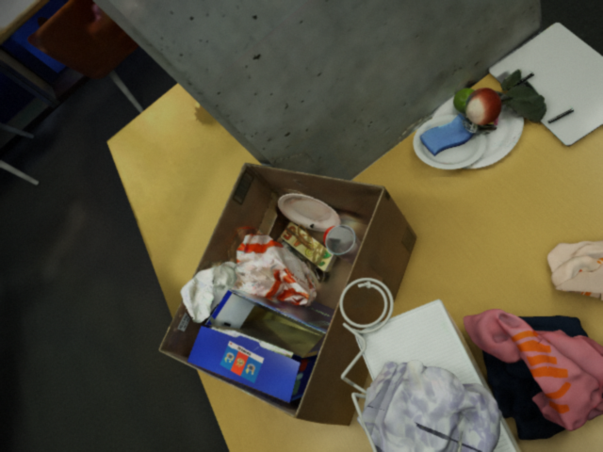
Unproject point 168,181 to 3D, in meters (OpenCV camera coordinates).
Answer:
(-0.432, -0.145, 1.713)

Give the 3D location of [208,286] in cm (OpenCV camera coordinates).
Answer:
(-20.0, 13.1, 114.2)

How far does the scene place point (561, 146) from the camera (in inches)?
47.07

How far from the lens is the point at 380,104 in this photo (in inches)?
49.03

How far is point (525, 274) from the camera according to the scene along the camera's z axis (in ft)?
3.68

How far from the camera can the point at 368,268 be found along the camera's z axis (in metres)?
1.06

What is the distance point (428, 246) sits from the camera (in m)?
1.24

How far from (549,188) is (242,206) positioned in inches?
27.31

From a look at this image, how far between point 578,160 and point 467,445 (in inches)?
28.91

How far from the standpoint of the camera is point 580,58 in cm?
124.5

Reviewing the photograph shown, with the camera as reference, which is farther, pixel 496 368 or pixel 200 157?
pixel 200 157

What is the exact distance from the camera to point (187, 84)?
38.34 inches

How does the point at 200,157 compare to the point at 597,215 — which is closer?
the point at 597,215

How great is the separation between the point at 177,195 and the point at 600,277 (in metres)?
1.19

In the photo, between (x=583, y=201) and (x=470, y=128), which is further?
(x=470, y=128)

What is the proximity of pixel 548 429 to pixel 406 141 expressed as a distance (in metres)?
0.74

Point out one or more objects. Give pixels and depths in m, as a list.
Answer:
- pink cloth [565, 374]: 0.881 m
- toy radish [533, 107]: 1.230 m
- blue package [293, 374]: 0.997 m
- white crumpled bag [195, 296]: 1.142 m
- patterned cloth [473, 406]: 0.719 m
- leaning plate [318, 211]: 1.323 m

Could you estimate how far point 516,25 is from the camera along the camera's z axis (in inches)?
50.11
